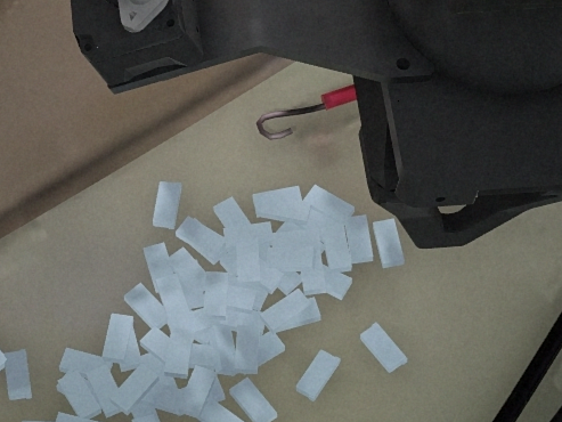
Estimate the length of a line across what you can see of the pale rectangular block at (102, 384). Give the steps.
Physical size: about 1.4 cm
Endpoints: (95, 369), (117, 413)
Size in the image = sqrt((117 - 95)^2 + (413 - 369)^2) = 49 px
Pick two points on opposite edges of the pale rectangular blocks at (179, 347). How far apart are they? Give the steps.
Physical size: about 1.4 cm
Endpoints: (175, 377), (183, 329)
Size in the image = sqrt((183 - 175)^2 + (377 - 329)^2) = 49 px
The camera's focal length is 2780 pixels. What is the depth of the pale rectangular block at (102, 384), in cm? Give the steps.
Distance = focal length * physical size / size in the image = 2780 * 1.4 / 49 = 79.4 cm
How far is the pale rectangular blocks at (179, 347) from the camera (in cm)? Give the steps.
Distance = focal length * physical size / size in the image = 2780 * 1.4 / 49 = 79.4 cm
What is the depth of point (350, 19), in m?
0.68
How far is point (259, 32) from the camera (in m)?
0.67
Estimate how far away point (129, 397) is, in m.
0.76
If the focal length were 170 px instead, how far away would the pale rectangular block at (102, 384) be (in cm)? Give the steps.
Distance = focal length * physical size / size in the image = 170 * 1.4 / 49 = 4.9 cm
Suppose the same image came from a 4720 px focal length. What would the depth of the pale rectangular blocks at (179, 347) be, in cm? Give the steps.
Distance = focal length * physical size / size in the image = 4720 * 1.4 / 49 = 134.9 cm
